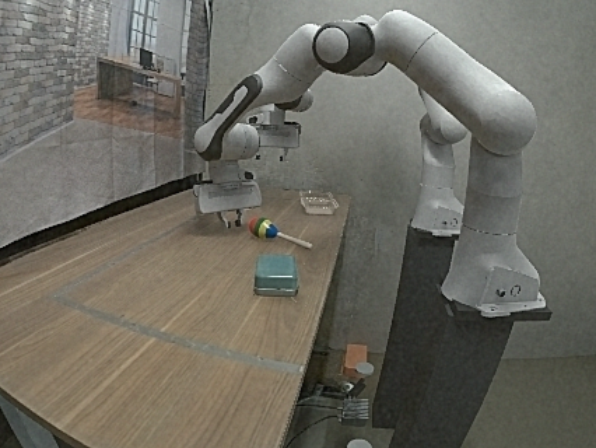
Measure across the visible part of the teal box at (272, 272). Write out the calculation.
True span ≈ 7.8 cm
Endpoints: (254, 272), (297, 272)
Apparent span = 297 − 254 = 43 px
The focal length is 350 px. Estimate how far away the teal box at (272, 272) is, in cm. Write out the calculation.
Distance from the camera = focal length × true span ÷ apparent span = 350 × 7.8 ÷ 43 = 63.5 cm
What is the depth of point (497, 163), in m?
0.560
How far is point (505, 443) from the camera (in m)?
1.000
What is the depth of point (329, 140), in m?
1.611
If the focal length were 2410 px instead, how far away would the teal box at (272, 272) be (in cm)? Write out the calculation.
Distance from the camera = focal length × true span ÷ apparent span = 2410 × 7.8 ÷ 43 = 437.2 cm
